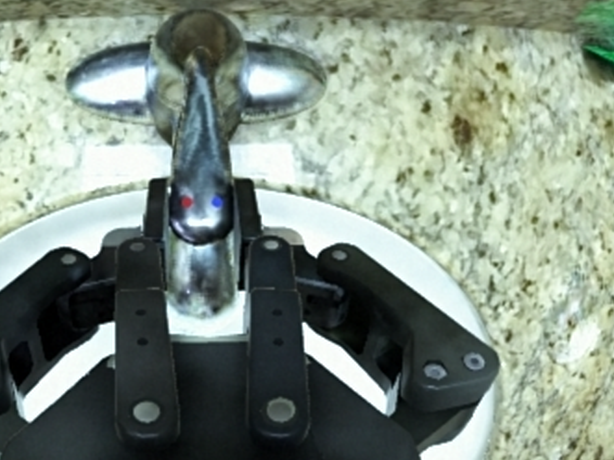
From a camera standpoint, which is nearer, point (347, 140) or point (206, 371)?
point (206, 371)

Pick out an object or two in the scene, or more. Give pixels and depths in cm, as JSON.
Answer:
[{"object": "faucet", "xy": [197, 60], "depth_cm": 19.0}]

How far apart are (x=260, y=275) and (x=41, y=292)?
55mm

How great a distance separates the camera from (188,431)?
3.83 inches

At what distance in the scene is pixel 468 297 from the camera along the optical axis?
1.150 ft

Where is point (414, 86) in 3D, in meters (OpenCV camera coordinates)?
(0.073, -0.091, 0.336)

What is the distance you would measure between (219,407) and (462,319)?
335mm

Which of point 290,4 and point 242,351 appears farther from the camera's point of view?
point 290,4

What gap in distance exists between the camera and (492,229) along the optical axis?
349mm

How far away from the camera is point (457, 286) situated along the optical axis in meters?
0.35

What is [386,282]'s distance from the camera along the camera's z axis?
13.7 centimetres

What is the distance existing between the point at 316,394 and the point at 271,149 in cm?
22.3

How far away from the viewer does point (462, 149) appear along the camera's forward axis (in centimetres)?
34.4

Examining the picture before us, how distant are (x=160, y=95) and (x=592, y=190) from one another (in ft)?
1.06

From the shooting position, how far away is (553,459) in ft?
1.20

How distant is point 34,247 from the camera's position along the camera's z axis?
0.38 m

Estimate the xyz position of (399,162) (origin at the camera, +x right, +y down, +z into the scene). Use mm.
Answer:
(60, -41, 334)

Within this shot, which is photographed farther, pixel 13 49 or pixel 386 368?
pixel 13 49
